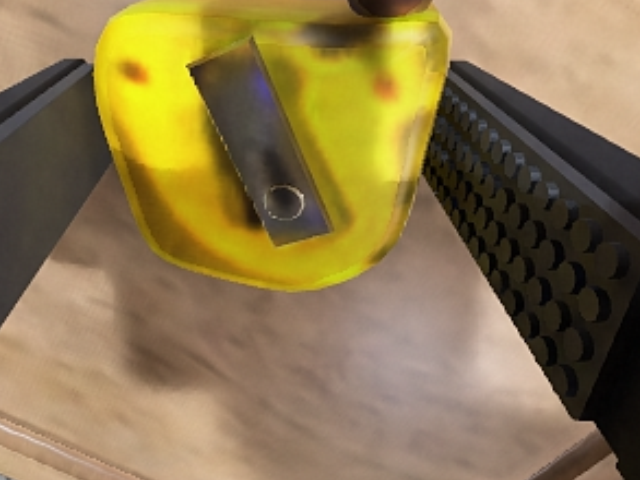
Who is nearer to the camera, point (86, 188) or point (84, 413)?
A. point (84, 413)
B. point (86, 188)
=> B
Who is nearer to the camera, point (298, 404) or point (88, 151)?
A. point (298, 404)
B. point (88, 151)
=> B
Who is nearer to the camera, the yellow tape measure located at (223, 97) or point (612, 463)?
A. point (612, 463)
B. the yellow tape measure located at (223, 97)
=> B
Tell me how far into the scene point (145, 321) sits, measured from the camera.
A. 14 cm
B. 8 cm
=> A
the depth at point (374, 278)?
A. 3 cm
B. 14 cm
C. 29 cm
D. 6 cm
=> B
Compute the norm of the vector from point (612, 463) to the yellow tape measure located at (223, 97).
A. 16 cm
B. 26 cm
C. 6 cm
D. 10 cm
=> A
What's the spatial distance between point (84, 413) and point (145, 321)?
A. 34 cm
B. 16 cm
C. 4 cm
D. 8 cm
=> C
